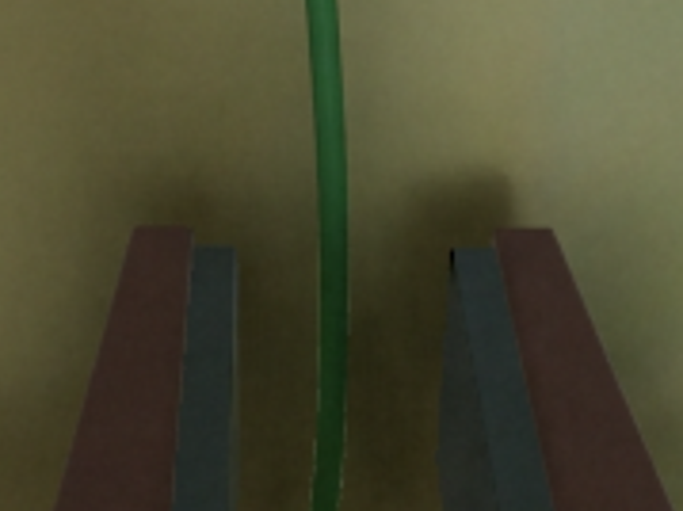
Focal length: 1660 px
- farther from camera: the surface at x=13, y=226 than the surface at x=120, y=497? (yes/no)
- yes
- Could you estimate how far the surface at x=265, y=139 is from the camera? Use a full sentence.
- Looking through the camera, the surface at x=265, y=139 is about 12.6 cm away.
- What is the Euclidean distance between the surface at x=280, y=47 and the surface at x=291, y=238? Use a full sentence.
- As the crow flies, the surface at x=280, y=47 to the surface at x=291, y=238 is 1.5 cm.
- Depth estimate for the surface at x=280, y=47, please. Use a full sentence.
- The camera sees the surface at x=280, y=47 at a depth of 12.3 cm.
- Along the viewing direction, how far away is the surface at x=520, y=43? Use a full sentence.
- From the lens, the surface at x=520, y=43 is about 12.4 cm away.
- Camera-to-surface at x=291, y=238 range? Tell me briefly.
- The surface at x=291, y=238 sits 12.9 cm from the camera.
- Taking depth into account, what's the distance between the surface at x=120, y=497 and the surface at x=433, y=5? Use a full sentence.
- Measured point to point, the surface at x=120, y=497 and the surface at x=433, y=5 are 4.9 cm apart.
